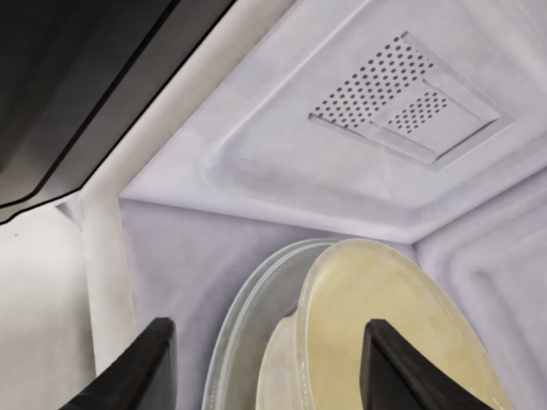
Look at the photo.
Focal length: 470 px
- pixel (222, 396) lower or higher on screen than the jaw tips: Lower
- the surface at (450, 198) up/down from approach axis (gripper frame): Down: 2.7cm
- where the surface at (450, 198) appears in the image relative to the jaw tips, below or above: Above
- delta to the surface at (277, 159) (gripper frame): Right: 0.6cm, up: 2.3cm, forward: 11.4cm
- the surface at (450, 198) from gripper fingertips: 23.8cm
